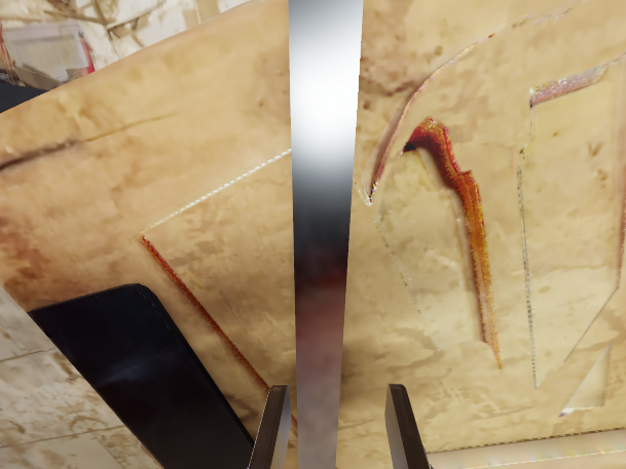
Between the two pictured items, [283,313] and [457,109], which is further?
[283,313]

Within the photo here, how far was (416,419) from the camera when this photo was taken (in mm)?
156

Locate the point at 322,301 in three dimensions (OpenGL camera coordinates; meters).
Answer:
(0.006, -0.033, -0.127)

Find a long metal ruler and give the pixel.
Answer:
(319, 336)

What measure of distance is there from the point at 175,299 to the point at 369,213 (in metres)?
0.112

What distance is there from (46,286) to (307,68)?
0.174m

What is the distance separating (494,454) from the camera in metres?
0.153

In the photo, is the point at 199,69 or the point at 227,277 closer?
the point at 199,69

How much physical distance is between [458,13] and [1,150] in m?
0.195

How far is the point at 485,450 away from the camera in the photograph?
0.512 feet

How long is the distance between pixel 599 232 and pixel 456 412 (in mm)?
130

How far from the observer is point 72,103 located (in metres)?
0.107

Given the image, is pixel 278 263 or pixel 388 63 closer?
pixel 388 63

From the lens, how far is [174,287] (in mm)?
137

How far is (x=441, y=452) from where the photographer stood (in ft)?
0.537

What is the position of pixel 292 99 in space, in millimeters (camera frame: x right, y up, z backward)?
(-7, 54, -93)

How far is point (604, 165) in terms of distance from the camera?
0.289ft

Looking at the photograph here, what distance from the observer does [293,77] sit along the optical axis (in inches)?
3.55
